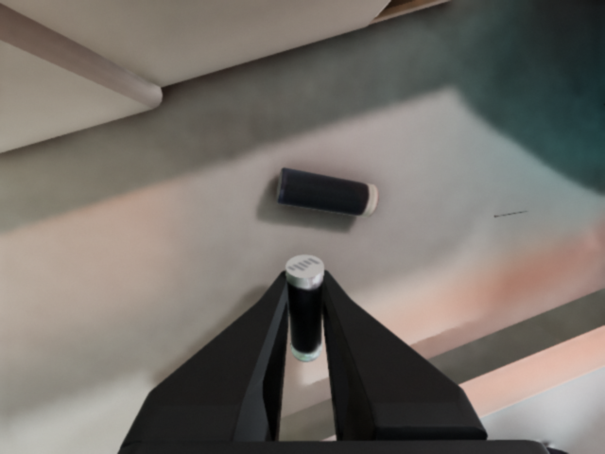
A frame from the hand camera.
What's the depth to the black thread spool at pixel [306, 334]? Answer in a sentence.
The black thread spool at pixel [306, 334] sits 11.4 centimeters from the camera.

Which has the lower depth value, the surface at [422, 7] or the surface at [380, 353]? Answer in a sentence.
Of the surface at [422, 7] and the surface at [380, 353], the lower depth value goes to the surface at [380, 353].

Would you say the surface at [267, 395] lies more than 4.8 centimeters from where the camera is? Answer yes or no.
Yes

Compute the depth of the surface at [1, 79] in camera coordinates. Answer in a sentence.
Measured from the camera, the surface at [1, 79] is 5.6 centimeters away.

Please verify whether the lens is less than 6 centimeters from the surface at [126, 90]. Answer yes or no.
No

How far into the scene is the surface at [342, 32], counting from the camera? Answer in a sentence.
Judging by eye, the surface at [342, 32] is 10.8 centimeters from the camera.

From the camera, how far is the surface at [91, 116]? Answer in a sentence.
The camera is separated from the surface at [91, 116] by 9.4 centimeters.

